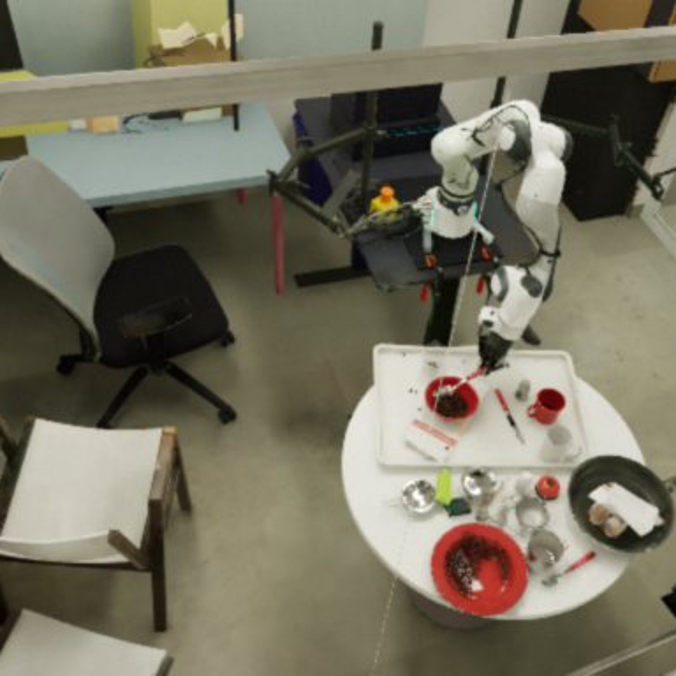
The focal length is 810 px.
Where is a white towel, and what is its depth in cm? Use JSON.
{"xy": [629, 507], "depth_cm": 220.4}
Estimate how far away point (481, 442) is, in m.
2.394
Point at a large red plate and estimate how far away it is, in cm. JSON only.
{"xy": [497, 601], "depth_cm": 206.1}
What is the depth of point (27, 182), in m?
2.493
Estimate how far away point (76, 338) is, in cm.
333.5
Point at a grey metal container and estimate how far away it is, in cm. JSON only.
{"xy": [543, 557], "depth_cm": 217.9}
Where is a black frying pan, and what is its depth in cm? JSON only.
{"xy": [653, 488], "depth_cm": 235.2}
